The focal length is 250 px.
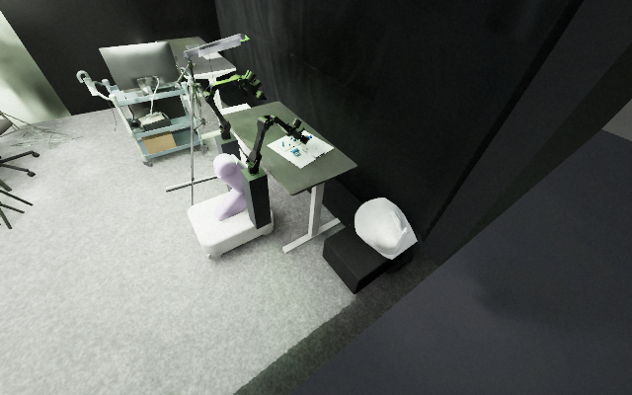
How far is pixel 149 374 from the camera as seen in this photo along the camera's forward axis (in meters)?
1.611

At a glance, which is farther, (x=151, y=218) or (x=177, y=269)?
(x=151, y=218)

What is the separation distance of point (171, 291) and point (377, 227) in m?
1.684

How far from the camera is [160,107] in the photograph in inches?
111.73

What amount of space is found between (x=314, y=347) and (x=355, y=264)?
0.644 m

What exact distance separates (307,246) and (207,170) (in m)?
1.546

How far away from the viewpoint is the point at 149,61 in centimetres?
238.0

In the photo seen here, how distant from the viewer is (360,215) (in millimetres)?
2049

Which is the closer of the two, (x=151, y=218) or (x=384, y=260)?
(x=384, y=260)

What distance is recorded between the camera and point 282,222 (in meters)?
2.519

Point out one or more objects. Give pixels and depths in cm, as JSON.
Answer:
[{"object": "stand", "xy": [215, 46], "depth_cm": 167.9}, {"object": "white sack", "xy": [378, 217], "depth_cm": 201.8}, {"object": "white task board", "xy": [308, 156], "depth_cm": 197.1}, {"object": "black box", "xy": [353, 251], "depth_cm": 202.7}]

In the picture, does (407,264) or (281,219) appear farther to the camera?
(281,219)

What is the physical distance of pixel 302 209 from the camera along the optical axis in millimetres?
2653

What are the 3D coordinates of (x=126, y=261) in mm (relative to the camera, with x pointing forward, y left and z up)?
(2125, 1584, -534)

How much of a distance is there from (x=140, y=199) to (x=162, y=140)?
74.3 centimetres

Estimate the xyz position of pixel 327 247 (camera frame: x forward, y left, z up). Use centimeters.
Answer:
(209.9, -9.4, -41.3)

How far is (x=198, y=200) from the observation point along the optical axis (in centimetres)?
263.6

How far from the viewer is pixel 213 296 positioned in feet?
6.477
